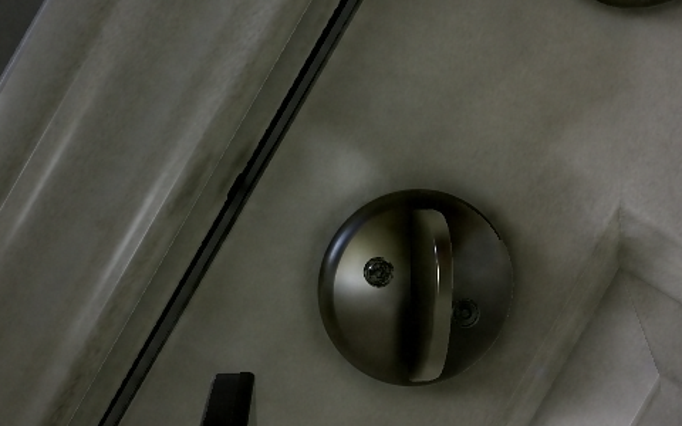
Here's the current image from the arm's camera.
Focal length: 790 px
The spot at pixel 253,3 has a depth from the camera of 22.1 cm.
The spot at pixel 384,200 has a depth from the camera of 24.1 cm.
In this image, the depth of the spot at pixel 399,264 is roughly 23.9 cm.
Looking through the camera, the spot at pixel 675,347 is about 27.4 cm away.
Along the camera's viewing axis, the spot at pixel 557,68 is 25.3 cm out.
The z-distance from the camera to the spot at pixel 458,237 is 24.2 cm.
